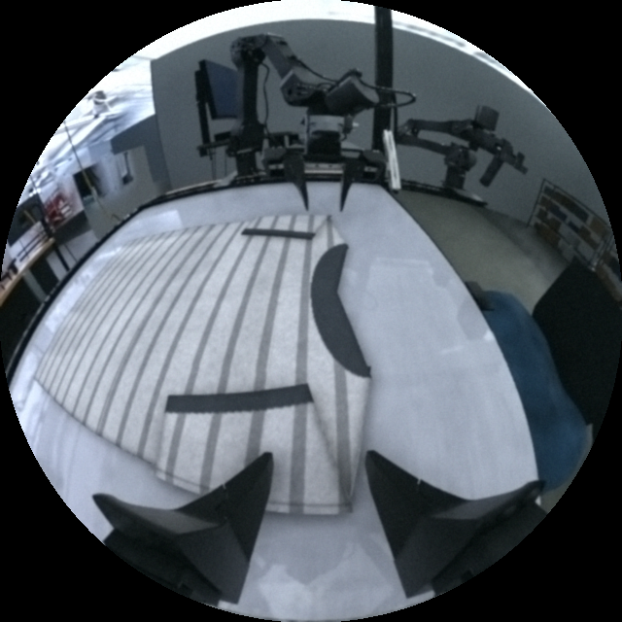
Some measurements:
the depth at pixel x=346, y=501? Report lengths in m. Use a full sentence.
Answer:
The estimated depth of pixel x=346, y=501 from the camera is 0.081 meters.
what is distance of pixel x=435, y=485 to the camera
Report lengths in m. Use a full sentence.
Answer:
The estimated depth of pixel x=435, y=485 from the camera is 0.086 meters.
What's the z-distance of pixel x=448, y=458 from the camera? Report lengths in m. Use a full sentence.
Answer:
From the lens, pixel x=448, y=458 is about 0.096 meters away.
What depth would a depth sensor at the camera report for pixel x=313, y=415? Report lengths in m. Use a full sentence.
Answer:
The estimated depth of pixel x=313, y=415 from the camera is 0.116 meters.
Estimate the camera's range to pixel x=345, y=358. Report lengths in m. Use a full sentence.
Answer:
The estimated depth of pixel x=345, y=358 from the camera is 0.147 meters.
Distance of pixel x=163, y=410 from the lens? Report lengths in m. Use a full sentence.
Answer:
The z-distance from the camera to pixel x=163, y=410 is 0.116 meters.
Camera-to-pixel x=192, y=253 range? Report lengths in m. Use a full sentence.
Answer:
Along the camera's viewing axis, pixel x=192, y=253 is 0.252 meters out.
